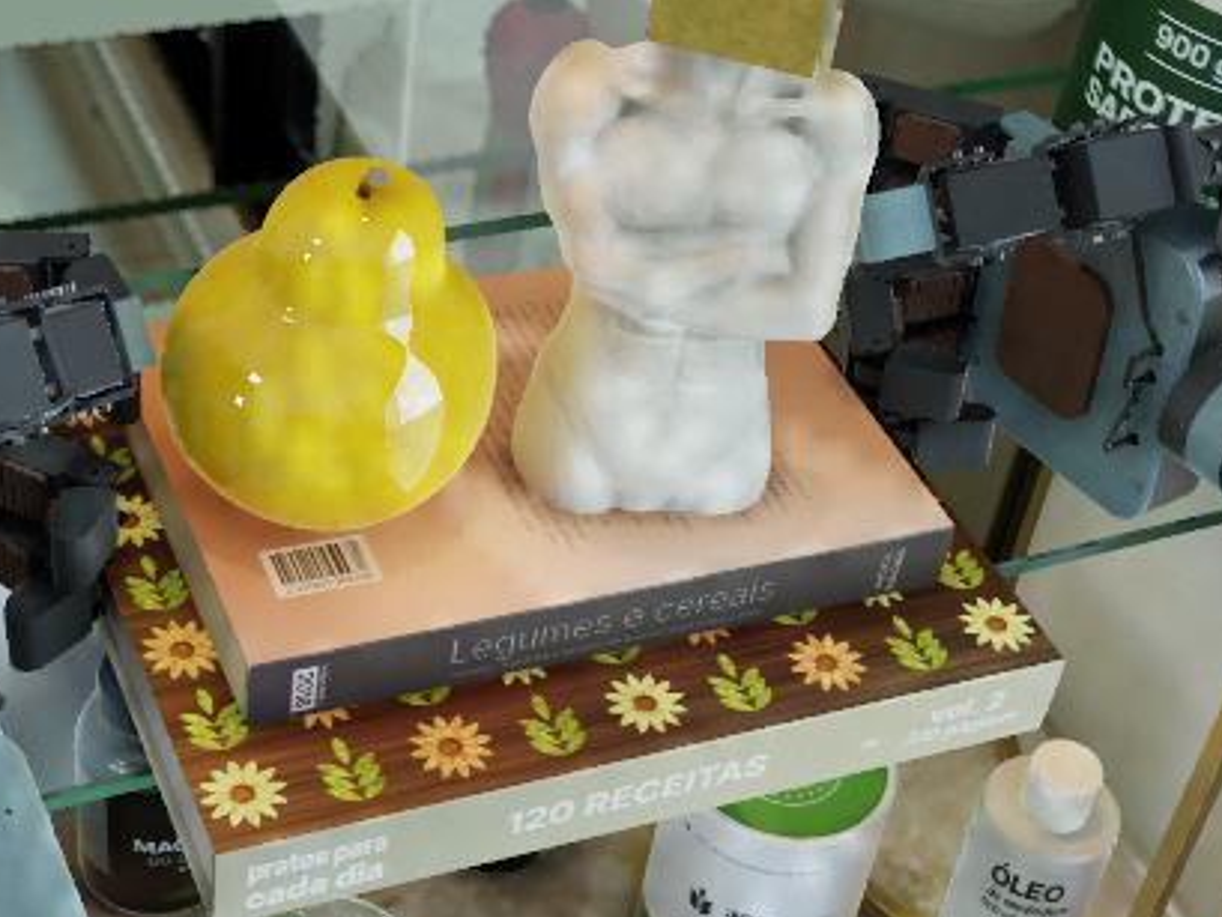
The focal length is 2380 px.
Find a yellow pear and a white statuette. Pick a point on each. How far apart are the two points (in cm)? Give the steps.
Yellow pear: at (371, 347), depth ≈ 65.4 cm
White statuette: at (730, 132), depth ≈ 64.4 cm
Difference across the image ≈ 11.3 cm
Depth difference = 65.4 - 64.4 = 1.0 cm
Straight-line distance = sqrt(difference across the image^2 + depth difference^2) = sqrt(11.3^2 + 1.0^2) = 11.3 cm
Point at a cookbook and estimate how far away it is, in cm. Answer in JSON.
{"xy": [637, 721], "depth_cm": 69.4}
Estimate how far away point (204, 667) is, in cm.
68.6
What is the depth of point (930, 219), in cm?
73.5
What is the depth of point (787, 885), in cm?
106.1
